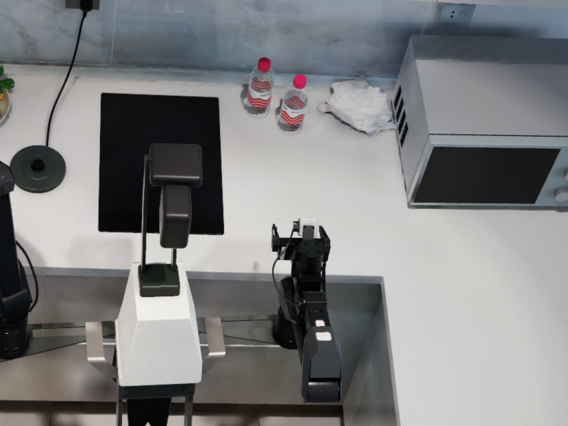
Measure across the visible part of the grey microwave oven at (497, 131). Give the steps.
True size: about 43.0 cm
Edge pixels: (497, 205), (499, 37)
Apparent size = sqrt((499 - 497)^2 + (205 - 37)^2) = 168 px
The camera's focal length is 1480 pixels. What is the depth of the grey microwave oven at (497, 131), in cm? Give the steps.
Distance from the camera = focal length * true size / apparent size = 1480 * 43.0 / 168 = 378.8 cm
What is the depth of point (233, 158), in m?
3.830
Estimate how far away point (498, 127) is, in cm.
363.0
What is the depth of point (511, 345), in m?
3.587
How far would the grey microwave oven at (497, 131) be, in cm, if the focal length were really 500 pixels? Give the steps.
Distance from the camera = focal length * true size / apparent size = 500 * 43.0 / 168 = 128.0 cm
